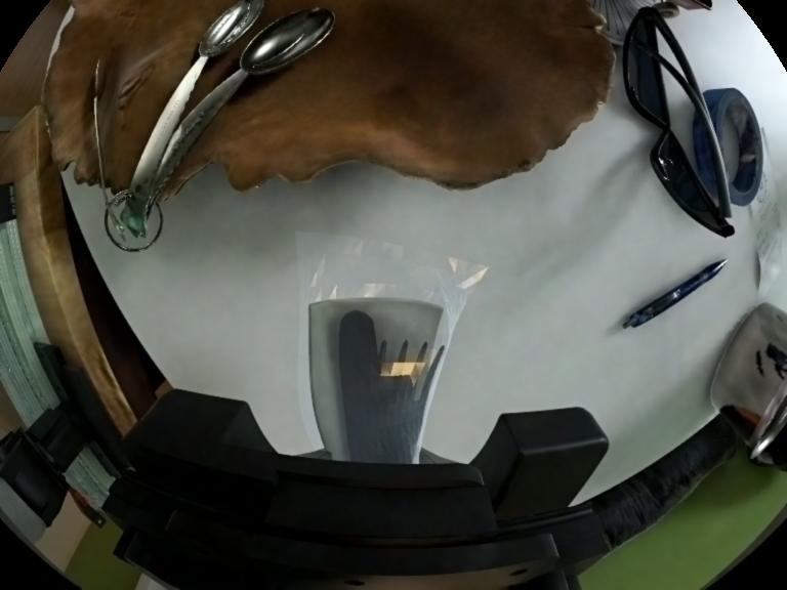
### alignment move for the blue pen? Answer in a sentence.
The in-plane displacement between the gripper axis and the blue pen amounts to 20.4 centimetres to the right and 6.2 centimetres up.

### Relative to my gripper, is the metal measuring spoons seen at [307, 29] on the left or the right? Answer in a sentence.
The metal measuring spoons seen at [307, 29] is positioned to the gripper's left.

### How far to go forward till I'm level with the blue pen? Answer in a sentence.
The forward offset of the blue pen from the gripper's fingertips along the gripper's axis is 4.7 centimetres.

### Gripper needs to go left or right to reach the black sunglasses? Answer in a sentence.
In this image, the black sunglasses sit on the gripper's right.

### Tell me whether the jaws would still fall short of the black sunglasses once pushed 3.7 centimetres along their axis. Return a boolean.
True

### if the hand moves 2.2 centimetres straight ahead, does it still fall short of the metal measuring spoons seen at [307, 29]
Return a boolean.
True

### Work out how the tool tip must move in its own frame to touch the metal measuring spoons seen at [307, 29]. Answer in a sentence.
In the end effector's frame, the offset from the fingertips to the metal measuring spoons seen at [307, 29] is 3.4 centimetres to the left, 21.2 centimetres up and 4.6 centimetres forward.

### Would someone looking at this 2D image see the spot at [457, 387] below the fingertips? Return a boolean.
False.

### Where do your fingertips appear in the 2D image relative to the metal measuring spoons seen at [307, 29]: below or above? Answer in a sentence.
In the 2D image, the fingertips are below the metal measuring spoons seen at [307, 29].

